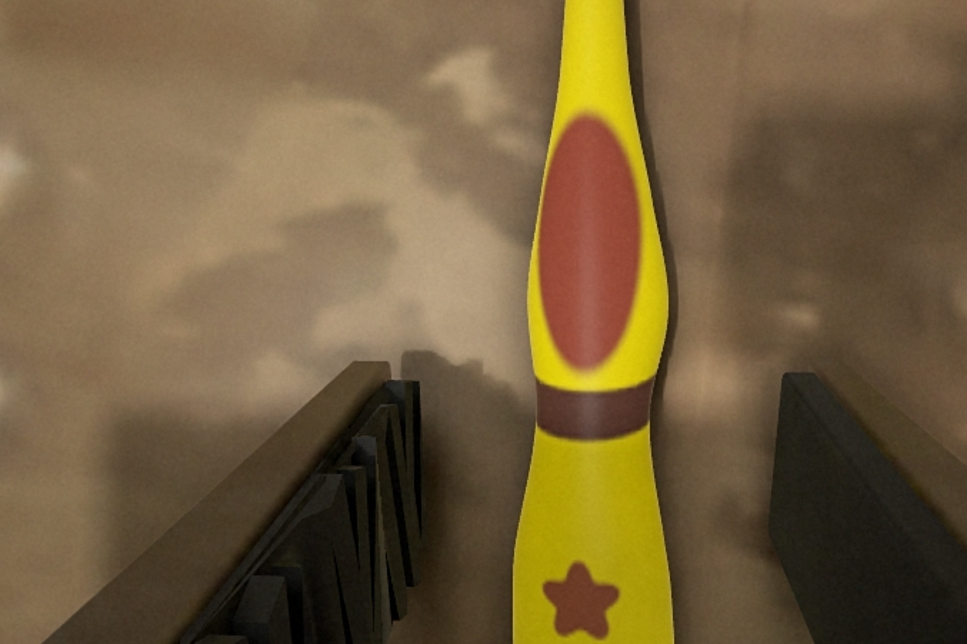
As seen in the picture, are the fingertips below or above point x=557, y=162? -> The fingertips appear below point x=557, y=162 in the picture.
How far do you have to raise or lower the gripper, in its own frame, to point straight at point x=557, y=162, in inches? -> Up: 1 inch.
